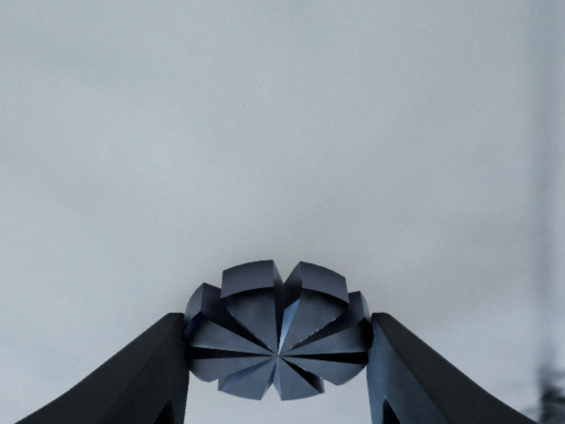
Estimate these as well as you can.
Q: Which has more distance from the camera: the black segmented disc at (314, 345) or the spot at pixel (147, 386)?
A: the black segmented disc at (314, 345)
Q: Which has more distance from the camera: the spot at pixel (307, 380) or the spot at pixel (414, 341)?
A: the spot at pixel (307, 380)
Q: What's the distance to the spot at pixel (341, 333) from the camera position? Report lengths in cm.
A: about 8.7 cm
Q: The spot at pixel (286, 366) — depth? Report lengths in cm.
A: about 9.3 cm
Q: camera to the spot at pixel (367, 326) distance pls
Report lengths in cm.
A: about 8.7 cm
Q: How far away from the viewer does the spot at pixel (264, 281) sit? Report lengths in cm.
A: about 8.1 cm
